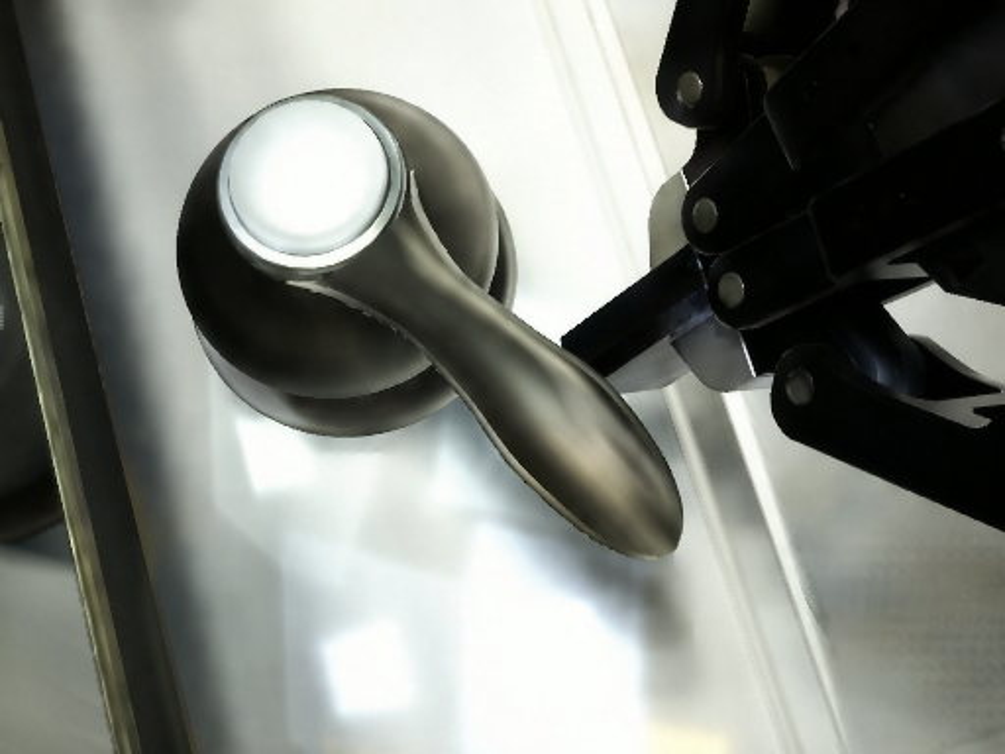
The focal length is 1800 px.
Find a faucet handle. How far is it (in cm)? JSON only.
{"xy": [379, 252], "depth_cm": 29.9}
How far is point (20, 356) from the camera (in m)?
0.227
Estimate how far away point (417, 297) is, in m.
0.291
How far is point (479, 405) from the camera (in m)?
0.280
